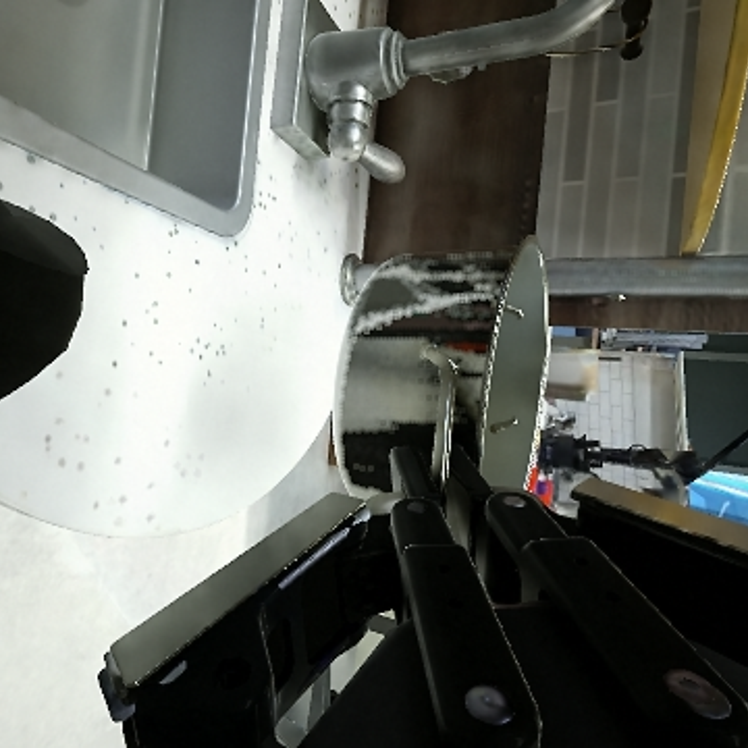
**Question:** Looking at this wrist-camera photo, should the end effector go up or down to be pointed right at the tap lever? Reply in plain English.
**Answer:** In this camera frame, the fingers aim at the tap lever once they move up.

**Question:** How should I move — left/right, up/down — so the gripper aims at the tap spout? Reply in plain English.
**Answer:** The horizontal and vertical correction to target the tap spout is 6.1 cm right and 17.7 cm up.

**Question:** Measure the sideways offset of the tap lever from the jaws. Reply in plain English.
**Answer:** Seen from the wrist camera, the tap lever is offset from the fingertips by 1.4 cm left.

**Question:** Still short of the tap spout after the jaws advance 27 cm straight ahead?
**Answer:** no

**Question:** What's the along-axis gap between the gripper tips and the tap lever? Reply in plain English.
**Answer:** The approach depth from the fingertips to the tap lever is about 20.3 cm.

